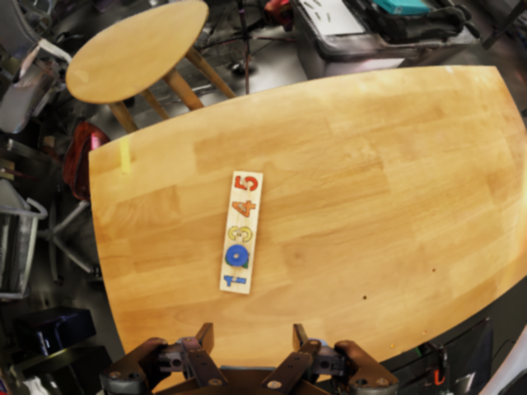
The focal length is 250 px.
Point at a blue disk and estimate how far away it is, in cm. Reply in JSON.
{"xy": [237, 250], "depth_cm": 41.4}
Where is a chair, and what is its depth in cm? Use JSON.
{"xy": [38, 79], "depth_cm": 96.4}
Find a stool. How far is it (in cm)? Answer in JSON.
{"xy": [170, 32], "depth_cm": 48.8}
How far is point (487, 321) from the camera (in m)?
0.365
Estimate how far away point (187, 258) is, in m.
0.440
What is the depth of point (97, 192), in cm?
47.5
